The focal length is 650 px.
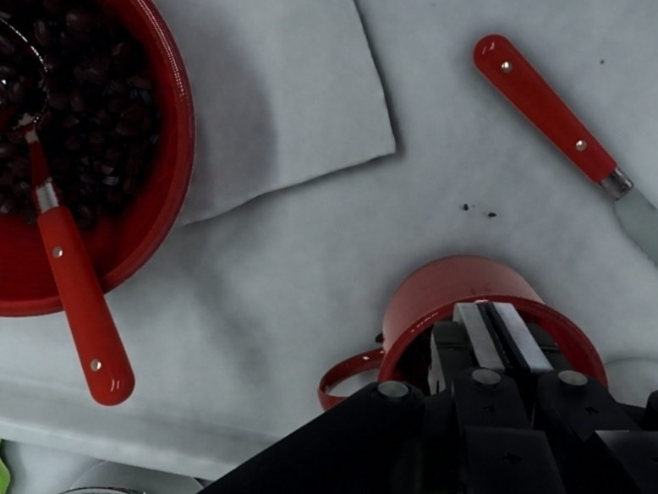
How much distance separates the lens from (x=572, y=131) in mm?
293

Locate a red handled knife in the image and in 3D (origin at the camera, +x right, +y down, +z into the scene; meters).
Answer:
(644,228), at (0.151, -0.009, 0.310)

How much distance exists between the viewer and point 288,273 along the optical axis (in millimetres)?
330

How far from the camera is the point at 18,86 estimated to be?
11.50 inches

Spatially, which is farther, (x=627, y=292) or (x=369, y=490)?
(x=627, y=292)

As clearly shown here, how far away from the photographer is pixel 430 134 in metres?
0.307

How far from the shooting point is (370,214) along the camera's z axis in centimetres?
31.9

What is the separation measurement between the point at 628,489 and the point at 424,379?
24.5 cm

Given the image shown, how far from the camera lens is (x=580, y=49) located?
0.962 ft

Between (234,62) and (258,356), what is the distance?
15.0 centimetres

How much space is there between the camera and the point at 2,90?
0.295 metres

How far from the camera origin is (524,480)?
0.087 m

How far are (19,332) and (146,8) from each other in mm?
197

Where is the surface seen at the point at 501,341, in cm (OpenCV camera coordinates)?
(3.8, 2.1, 14.4)

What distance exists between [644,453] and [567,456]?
0.056ft

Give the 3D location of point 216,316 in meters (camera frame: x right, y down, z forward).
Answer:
(-0.058, 0.036, 0.338)

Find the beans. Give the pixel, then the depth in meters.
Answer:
[121, 158], 0.304 meters

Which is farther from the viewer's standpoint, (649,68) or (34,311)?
(649,68)

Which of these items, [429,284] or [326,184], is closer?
[429,284]
